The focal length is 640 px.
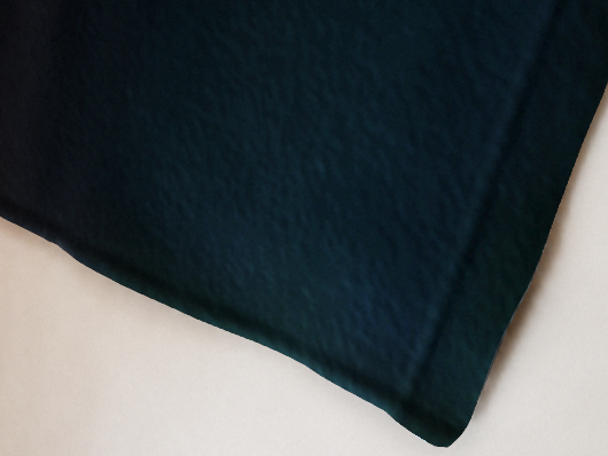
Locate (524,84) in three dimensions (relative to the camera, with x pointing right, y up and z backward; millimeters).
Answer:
(58, 38, -166)

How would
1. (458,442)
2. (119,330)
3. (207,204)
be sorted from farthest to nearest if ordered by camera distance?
1. (119,330)
2. (207,204)
3. (458,442)

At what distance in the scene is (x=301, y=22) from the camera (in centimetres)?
18.9

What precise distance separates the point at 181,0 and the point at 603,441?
0.181 m

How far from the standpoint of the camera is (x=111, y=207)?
0.226 m

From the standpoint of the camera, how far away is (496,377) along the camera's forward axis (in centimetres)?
18.3

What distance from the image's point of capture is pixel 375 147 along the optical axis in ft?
0.606

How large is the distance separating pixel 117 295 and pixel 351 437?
99 mm

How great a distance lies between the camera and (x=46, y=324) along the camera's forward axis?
0.252m

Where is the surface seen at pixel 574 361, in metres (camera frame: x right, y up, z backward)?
(0.074, -0.036, -0.174)

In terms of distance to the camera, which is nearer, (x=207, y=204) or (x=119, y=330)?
(x=207, y=204)

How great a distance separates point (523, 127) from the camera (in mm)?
168

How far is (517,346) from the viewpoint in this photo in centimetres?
17.9

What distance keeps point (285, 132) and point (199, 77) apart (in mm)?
35

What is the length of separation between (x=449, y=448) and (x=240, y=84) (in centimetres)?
12.8

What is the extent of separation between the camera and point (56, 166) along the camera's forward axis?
23.4 centimetres

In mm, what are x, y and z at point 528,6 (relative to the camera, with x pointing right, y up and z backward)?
(57, 57, -164)

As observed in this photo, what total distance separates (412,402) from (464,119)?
0.271ft

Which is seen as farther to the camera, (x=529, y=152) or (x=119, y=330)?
(x=119, y=330)

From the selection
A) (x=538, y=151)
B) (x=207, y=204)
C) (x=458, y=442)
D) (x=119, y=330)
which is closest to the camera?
(x=538, y=151)

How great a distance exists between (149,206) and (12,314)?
0.086m

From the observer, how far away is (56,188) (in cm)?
23.5
